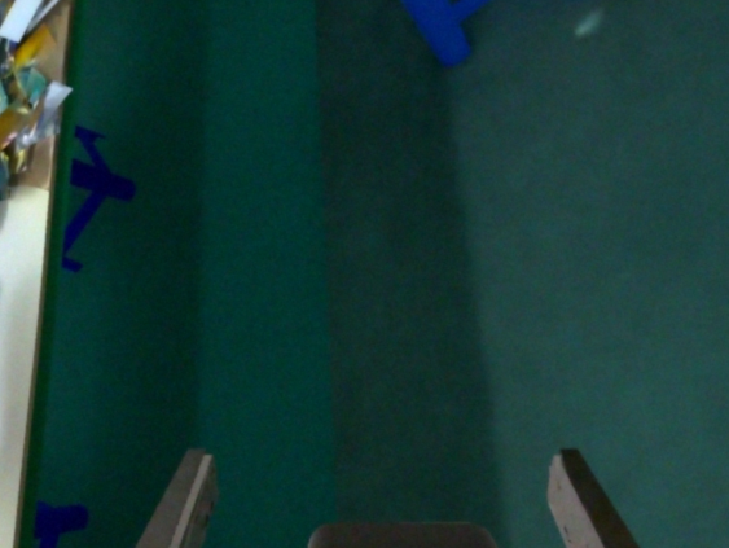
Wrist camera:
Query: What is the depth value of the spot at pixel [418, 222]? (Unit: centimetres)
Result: Looks like 119.8 centimetres.
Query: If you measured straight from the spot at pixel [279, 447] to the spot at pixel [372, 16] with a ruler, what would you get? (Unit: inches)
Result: Somewhere around 38.8 inches.
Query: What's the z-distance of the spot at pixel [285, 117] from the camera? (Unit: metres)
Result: The spot at pixel [285, 117] sits about 1.472 metres away.
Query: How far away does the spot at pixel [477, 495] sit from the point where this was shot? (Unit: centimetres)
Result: Estimated at 101.5 centimetres.
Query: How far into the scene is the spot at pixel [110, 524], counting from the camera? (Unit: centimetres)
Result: 147.7 centimetres, roughly.
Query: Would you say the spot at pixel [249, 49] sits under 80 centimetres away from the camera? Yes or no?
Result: No.
